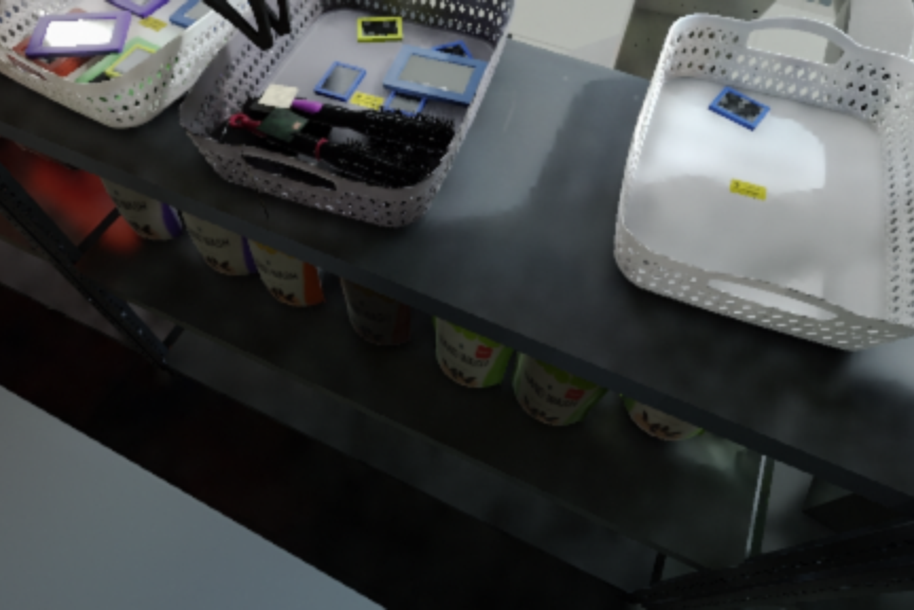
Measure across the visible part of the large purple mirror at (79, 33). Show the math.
Real size ≈ 10.8 cm
Endpoints: (31, 37), (126, 31)
Apparent size = √((126 − 31)² + (37 − 31)²) = 95 px
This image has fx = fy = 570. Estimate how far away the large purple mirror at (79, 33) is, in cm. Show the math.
Depth = focal length × real size / apparent size = 570 × 10.8 / 95 = 64.8 cm
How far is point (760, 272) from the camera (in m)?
0.525
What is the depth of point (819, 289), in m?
0.516
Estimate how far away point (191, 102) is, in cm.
55.1
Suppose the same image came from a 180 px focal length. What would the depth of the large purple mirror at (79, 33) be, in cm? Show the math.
Depth = focal length × real size / apparent size = 180 × 10.8 / 95 = 20.5 cm
